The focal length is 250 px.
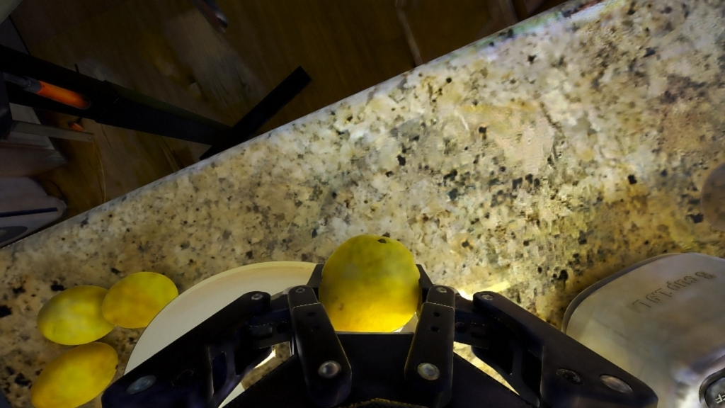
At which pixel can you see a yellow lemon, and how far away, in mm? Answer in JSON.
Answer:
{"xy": [72, 314], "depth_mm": 260}

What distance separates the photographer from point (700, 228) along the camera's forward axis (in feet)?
0.983

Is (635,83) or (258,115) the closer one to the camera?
(635,83)

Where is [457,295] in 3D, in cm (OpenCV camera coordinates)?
(4.7, 4.5, 12.3)

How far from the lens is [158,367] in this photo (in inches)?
2.76

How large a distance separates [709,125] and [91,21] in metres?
1.972

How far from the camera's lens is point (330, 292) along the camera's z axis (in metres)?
0.128

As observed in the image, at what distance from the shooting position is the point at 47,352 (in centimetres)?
31.9

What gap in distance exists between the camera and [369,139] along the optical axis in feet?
0.947

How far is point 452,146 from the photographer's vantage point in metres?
0.289

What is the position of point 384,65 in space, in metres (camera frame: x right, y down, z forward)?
(0.099, -0.637, 1.144)

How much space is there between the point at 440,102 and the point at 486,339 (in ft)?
0.824

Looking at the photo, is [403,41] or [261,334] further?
[403,41]

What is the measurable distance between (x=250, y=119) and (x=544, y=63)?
108.0cm

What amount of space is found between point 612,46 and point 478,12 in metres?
0.394

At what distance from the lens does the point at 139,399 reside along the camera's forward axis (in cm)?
6.0

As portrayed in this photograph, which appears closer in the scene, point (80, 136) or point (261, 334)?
point (261, 334)

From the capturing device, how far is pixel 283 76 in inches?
45.27
